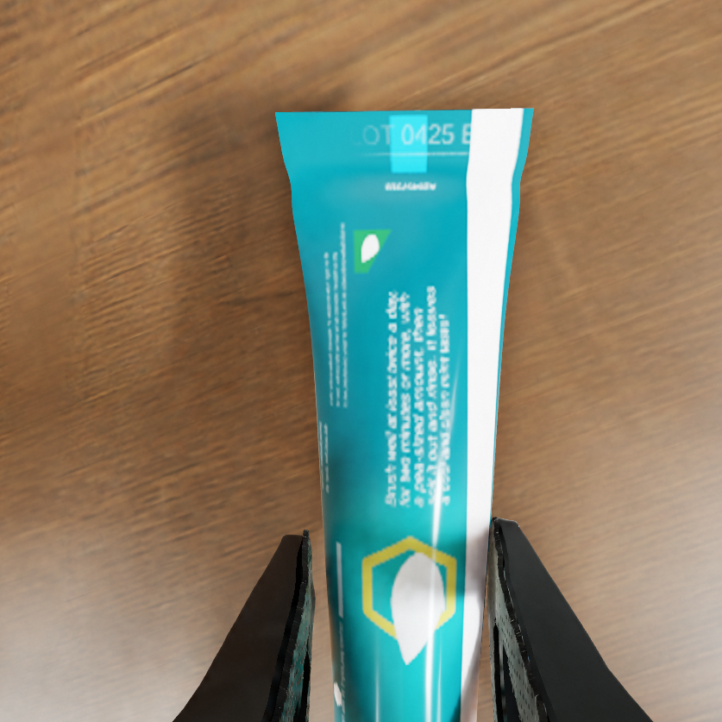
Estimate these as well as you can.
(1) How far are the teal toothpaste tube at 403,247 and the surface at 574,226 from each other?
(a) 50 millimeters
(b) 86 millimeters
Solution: a
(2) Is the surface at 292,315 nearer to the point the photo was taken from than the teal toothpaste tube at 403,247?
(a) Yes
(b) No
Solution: b
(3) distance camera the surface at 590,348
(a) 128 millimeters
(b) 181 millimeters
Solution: a
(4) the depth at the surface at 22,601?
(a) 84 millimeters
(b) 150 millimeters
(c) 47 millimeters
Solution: b
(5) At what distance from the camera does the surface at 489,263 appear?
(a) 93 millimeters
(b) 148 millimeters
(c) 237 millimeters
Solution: a
